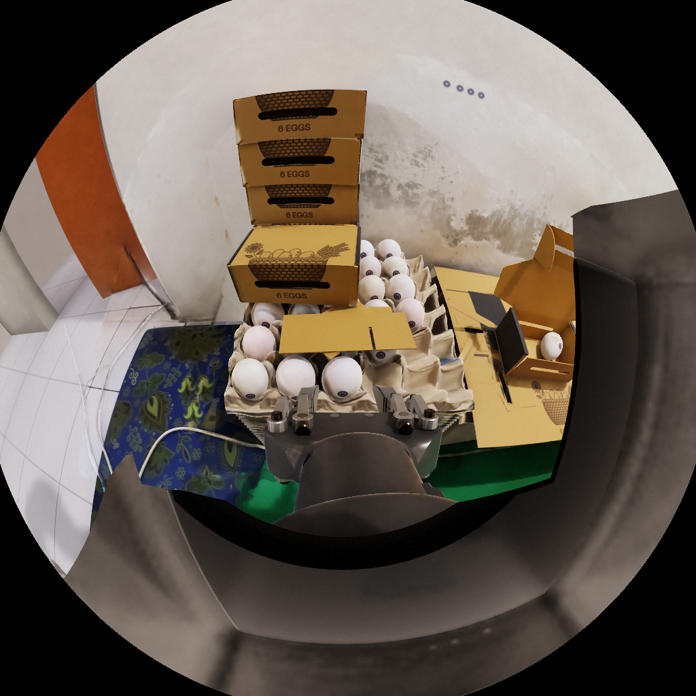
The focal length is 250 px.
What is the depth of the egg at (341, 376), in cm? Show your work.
True size: about 4.8 cm
Endpoints: (341, 356), (341, 400)
Size in the image = 400 - 356 = 44 px
Depth = focal length * true size / size in the image = 250 * 4.8 / 44 = 27.3 cm
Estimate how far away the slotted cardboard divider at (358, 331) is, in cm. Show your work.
True size: about 14.4 cm
Endpoints: (280, 334), (410, 330)
Size in the image = sqrt((410 - 280)^2 + (334 - 330)^2) = 130 px
Depth = focal length * true size / size in the image = 250 * 14.4 / 130 = 27.7 cm
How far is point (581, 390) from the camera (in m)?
0.011
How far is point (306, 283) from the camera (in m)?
0.279
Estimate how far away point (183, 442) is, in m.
0.405
